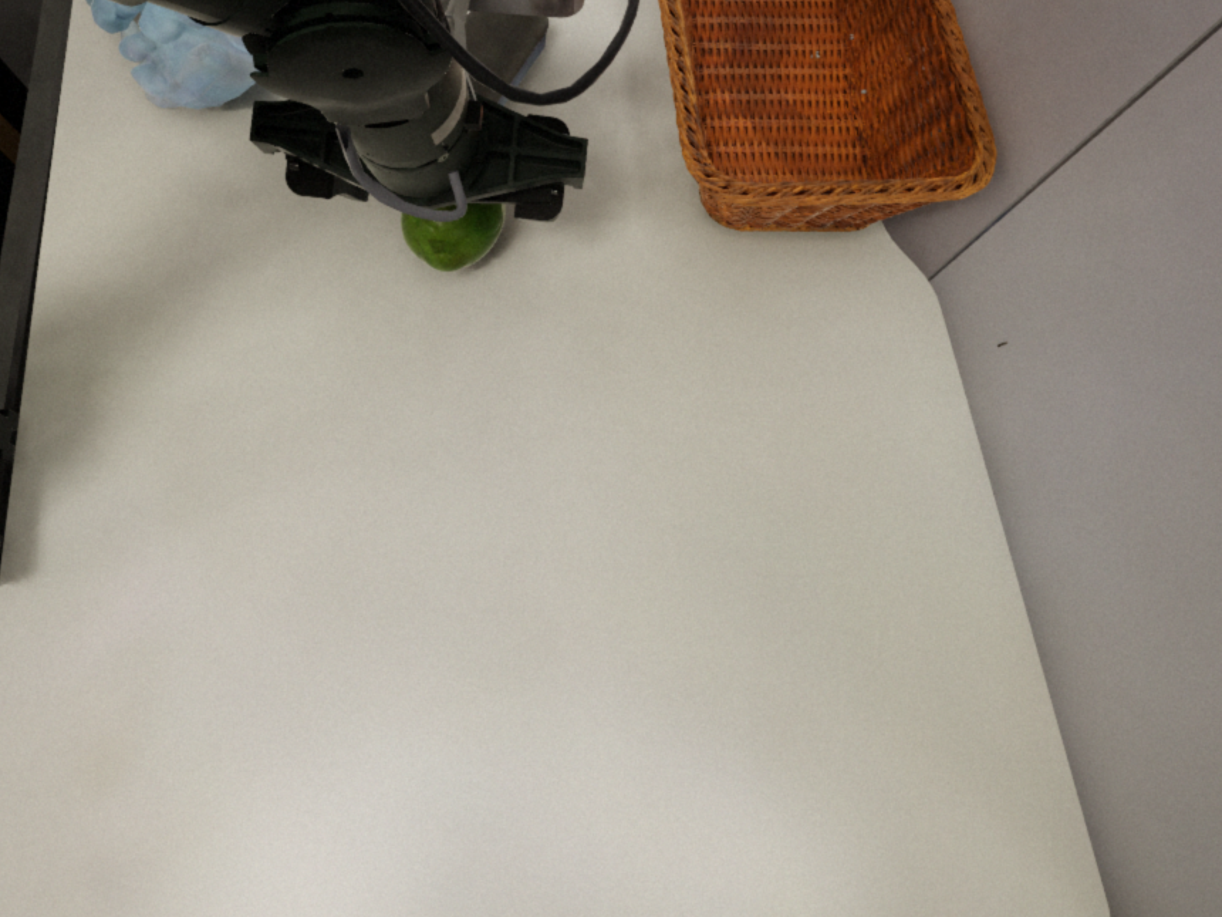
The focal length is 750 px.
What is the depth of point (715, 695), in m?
0.43
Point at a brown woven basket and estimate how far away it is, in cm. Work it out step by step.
Location: (770, 124)
Edge pixels: (666, 52), (954, 7)
Span in pixels = √((954 - 666)² + (52 - 7)²) = 291 px
True span ≈ 19.2 cm
Depth = focal length · true span / span in pixels = 750 · 19.2 / 291 = 49.5 cm
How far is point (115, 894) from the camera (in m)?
0.38
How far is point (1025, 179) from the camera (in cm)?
43.4
